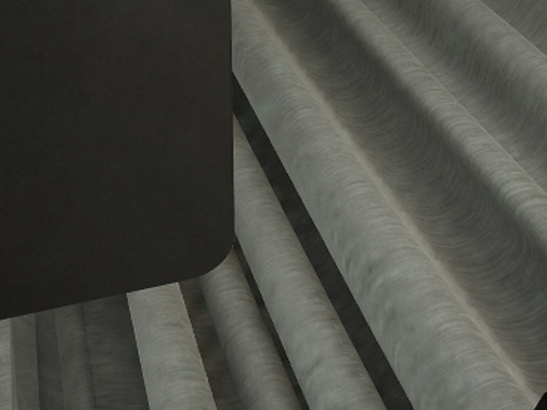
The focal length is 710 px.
Quick one: the spot at pixel [36, 373] or the spot at pixel [174, 176], which is farther out from the camera?
A: the spot at pixel [36, 373]
B: the spot at pixel [174, 176]
A
Quick one: the spot at pixel [31, 355] or the spot at pixel [329, 382], which is farther out from the camera?
A: the spot at pixel [31, 355]
B: the spot at pixel [329, 382]
A
Quick one: the spot at pixel [174, 48] or the spot at pixel [327, 323], which is farther out from the camera?
A: the spot at pixel [327, 323]
B: the spot at pixel [174, 48]
A
please estimate depth for the spot at pixel [72, 236]
A: 289 millimetres
B: 420 millimetres
C: 198 millimetres
A
Measure the straight-line distance from the spot at pixel [327, 323] to the spot at pixel [174, 48].
A: 186 millimetres
B: 307 millimetres
C: 509 millimetres
B
How far would I have to move to get from the spot at pixel [174, 176] to the spot at pixel [329, 382] in a straight line?
A: 137 millimetres
B: 246 millimetres
B
